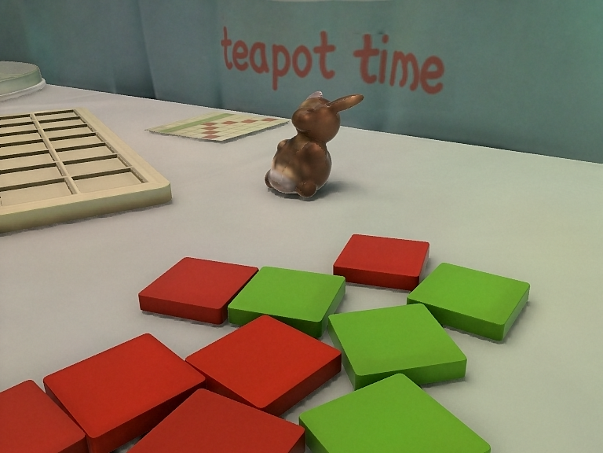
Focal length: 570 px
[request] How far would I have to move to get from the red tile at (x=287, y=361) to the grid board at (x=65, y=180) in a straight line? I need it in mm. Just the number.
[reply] 164
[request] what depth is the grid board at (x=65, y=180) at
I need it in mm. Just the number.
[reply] 246
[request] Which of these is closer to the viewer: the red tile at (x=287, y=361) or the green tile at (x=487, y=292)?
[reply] red tile
